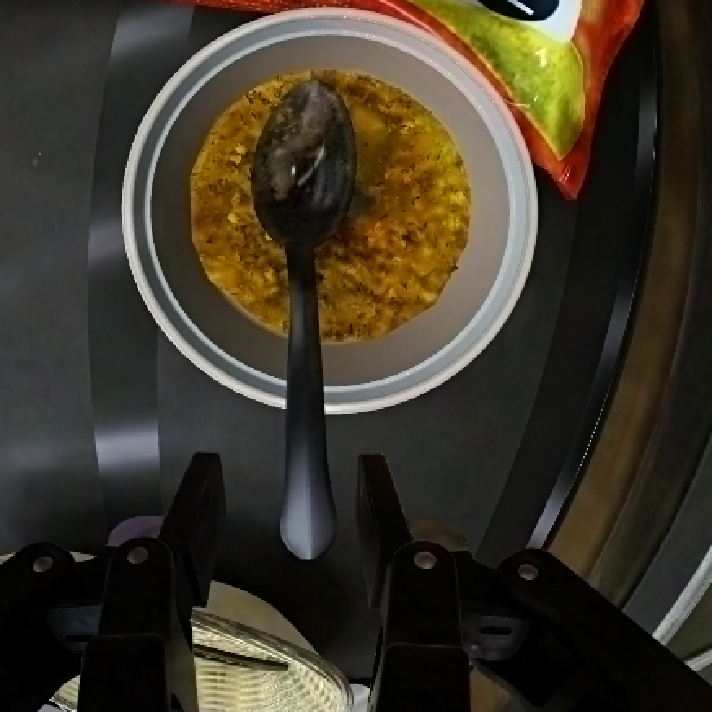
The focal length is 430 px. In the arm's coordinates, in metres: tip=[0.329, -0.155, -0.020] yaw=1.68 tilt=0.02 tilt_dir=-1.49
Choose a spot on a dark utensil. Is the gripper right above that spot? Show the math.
Dark utensil: pixel (307, 193)
Spot straight below the gripper: (290, 464)
Error right in the image ≈ 0.003 m
Error up in the image ≈ 0.077 m
Image right, in the arm's axes = (cos(yaw), sin(yaw)) = (cos(1.68), sin(1.68)) = (-0.109, 0.994)
Image up, in the arm's axes = (-sin(yaw), cos(yaw)) = (-0.994, -0.109)
Move = error right · image right + error up · image up = 0.003 · (-0.109, 0.994) + 0.077 · (-0.994, -0.109) = (-0.077, -0.005) m
Target = tip + move = (0.329, -0.155) + (-0.077, -0.005) = (0.252, -0.160) m
Distance to move = √((-0.077)² + (-0.005)²) = 0.077 m
Lined up (within 0.02 m)? 0.077 ≥ 0.02, so no
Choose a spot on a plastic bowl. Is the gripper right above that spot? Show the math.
Plastic bowl: pixel (370, 372)
Spot straight below the gripper: (290, 464)
Error right in the image ≈ 0.024 m
Error up in the image ≈ 0.021 m
Image right, in the arm's axes = (cos(yaw), sin(yaw)) = (cos(1.68), sin(1.68)) = (-0.109, 0.994)
Image up, in the arm's axes = (-sin(yaw), cos(yaw)) = (-0.994, -0.109)
Move = error right · image right + error up · image up = 0.024 · (-0.109, 0.994) + 0.021 · (-0.994, -0.109) = (-0.023, 0.022) m
Target = tip + move = (0.329, -0.155) + (-0.023, 0.022) = (0.306, -0.133) m
Distance to move = √((-0.023)² + 0.022²) = 0.032 m
Lined up (within 0.02 m)? 0.032 ≥ 0.02, so no
